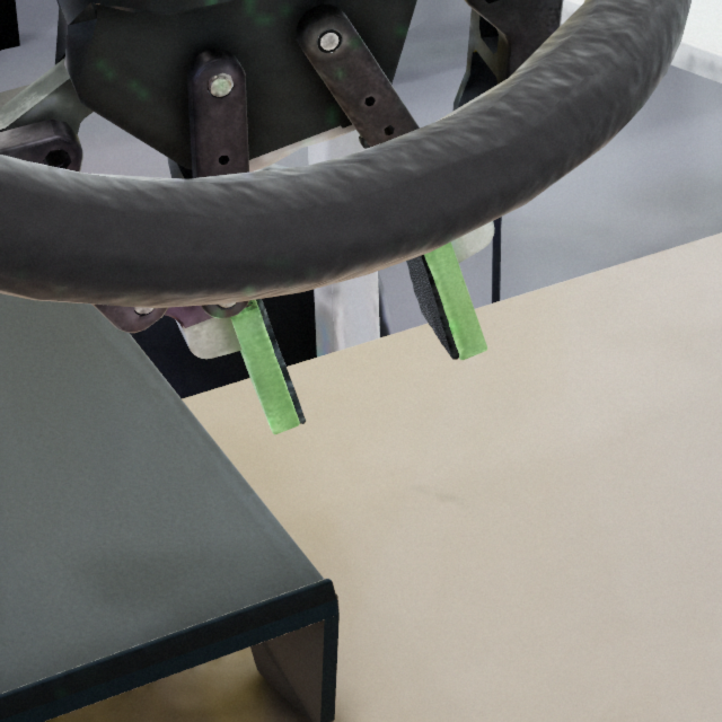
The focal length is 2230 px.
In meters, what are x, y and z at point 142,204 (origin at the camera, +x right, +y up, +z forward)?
(-0.029, 0.021, 0.294)

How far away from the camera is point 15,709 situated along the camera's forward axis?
2.124ft

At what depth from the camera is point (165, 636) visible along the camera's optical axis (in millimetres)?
667

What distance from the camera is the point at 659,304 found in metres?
1.028

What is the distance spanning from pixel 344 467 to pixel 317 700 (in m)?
0.182

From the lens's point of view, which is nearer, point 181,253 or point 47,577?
point 181,253

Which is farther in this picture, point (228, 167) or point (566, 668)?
point (566, 668)

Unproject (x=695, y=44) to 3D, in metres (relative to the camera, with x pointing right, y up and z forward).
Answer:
(0.216, 0.205, 1.443)

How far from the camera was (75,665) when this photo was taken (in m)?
0.665

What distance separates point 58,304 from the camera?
2.622ft

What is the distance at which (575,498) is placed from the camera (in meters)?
0.869

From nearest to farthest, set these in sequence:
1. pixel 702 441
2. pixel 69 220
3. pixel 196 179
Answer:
pixel 69 220 → pixel 196 179 → pixel 702 441

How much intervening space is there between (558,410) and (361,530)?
12.6 cm

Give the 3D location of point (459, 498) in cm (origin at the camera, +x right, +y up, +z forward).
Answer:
(3.9, -5.4, 87.2)

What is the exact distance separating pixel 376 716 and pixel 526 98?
1.414 ft

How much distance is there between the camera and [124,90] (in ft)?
1.556

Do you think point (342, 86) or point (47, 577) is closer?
point (342, 86)

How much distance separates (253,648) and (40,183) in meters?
0.494

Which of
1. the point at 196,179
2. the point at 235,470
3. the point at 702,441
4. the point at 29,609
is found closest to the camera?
the point at 196,179

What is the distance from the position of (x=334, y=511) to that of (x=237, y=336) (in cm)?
35.3

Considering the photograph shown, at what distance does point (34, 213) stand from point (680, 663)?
1.703 feet

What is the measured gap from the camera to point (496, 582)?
0.815 meters

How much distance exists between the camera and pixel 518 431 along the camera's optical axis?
92.0cm
